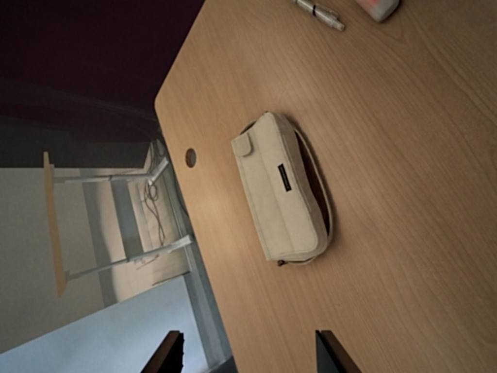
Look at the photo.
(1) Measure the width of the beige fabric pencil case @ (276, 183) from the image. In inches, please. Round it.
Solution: 5 inches
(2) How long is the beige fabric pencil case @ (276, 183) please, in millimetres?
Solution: 220 millimetres
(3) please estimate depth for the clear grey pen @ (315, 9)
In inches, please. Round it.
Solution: 10 inches
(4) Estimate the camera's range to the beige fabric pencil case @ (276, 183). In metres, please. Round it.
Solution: 0.28 metres
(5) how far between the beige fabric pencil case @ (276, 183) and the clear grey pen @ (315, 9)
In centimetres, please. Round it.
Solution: 23 centimetres
